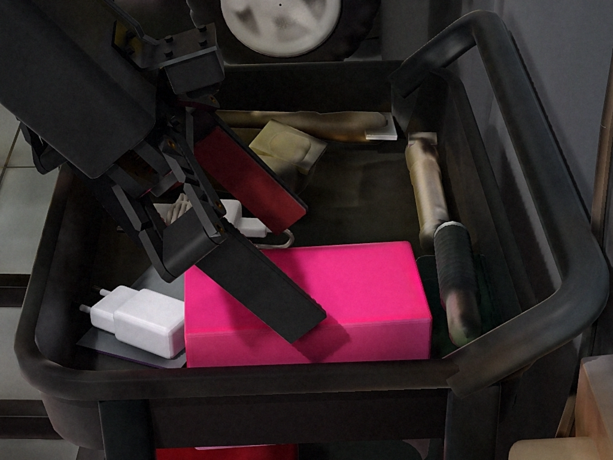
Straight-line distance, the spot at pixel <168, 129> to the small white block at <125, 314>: 6.9 in.
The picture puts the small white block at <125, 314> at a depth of 27.7 in.
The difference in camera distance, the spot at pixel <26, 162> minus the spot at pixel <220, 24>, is 45.3 in.
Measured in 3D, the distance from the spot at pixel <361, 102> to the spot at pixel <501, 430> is 11.0 in.
